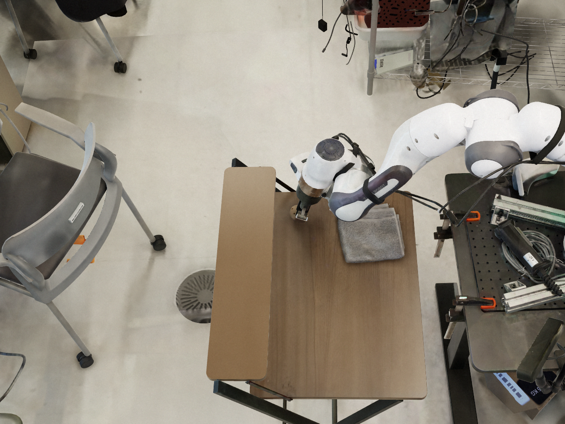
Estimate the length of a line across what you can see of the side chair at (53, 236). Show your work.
Real size: about 51.2 cm
Edge pixels: (3, 286), (115, 175)
Apparent size = sqrt((115 - 3)^2 + (286 - 175)^2) = 158 px
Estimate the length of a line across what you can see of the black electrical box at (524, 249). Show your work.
Real size: about 17.0 cm
Edge pixels: (499, 222), (541, 267)
Apparent size = sqrt((541 - 499)^2 + (267 - 222)^2) = 62 px
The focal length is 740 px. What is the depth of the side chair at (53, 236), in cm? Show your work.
Depth = focal length * real size / apparent size = 740 * 51.2 / 158 = 239.8 cm
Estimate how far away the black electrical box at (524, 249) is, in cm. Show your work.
Depth = focal length * real size / apparent size = 740 * 17.0 / 62 = 202.9 cm
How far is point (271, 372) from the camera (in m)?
1.925
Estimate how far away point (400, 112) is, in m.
3.286
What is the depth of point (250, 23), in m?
3.647
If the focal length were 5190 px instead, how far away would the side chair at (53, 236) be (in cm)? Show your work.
Depth = focal length * real size / apparent size = 5190 * 51.2 / 158 = 1681.8 cm
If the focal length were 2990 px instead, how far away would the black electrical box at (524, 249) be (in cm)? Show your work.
Depth = focal length * real size / apparent size = 2990 * 17.0 / 62 = 819.8 cm
